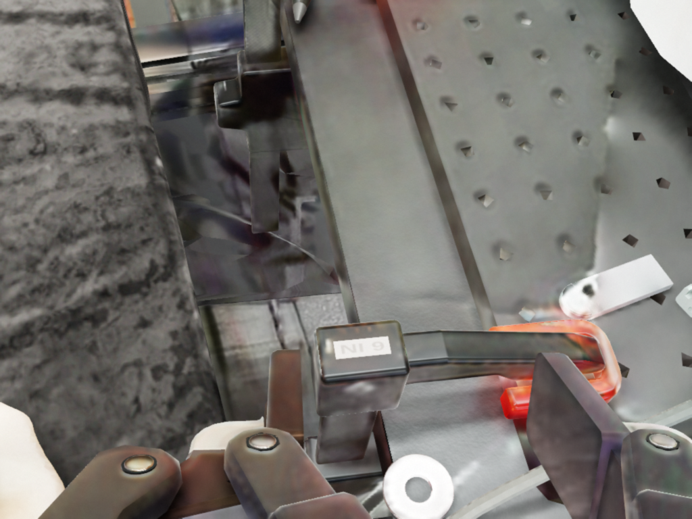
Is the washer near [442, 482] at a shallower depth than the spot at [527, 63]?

yes

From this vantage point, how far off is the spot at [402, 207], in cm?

30 cm

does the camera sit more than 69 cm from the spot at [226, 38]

yes

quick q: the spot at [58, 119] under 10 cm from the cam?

no

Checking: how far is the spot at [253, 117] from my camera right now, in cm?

43 cm

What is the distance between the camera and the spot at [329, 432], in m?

0.26 m

